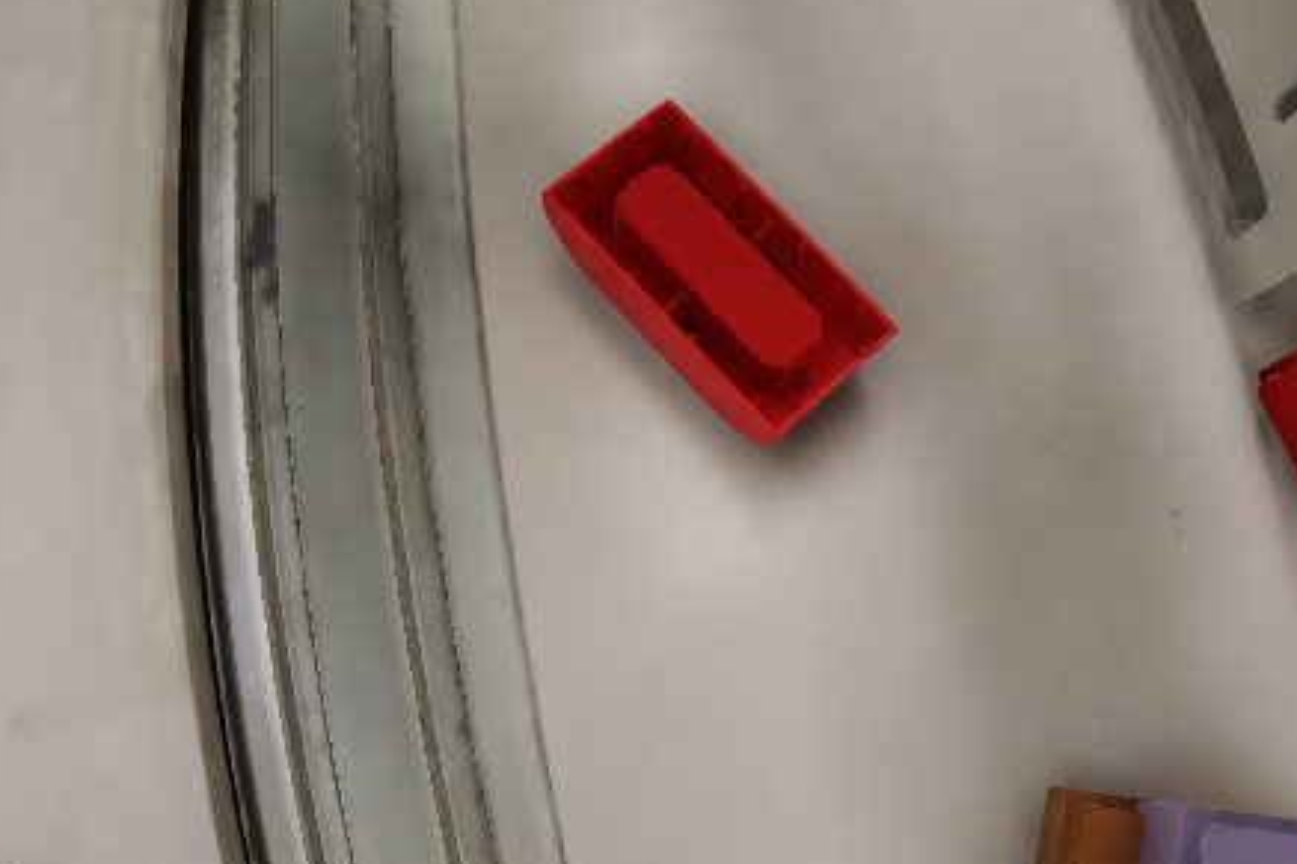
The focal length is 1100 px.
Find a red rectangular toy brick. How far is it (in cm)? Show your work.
Pixel: (642, 230)
Edge pixels: (643, 335), (780, 205)
Span in the image = √((780 − 643)² + (335 − 205)²) = 189 px
Real span ≈ 3.5 cm
Distance from the camera = focal length × real span ÷ span in the image = 1100 × 3.5 ÷ 189 = 20.4 cm
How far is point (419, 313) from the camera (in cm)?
22.5
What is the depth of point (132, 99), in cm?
19.8
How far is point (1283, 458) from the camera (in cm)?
23.6
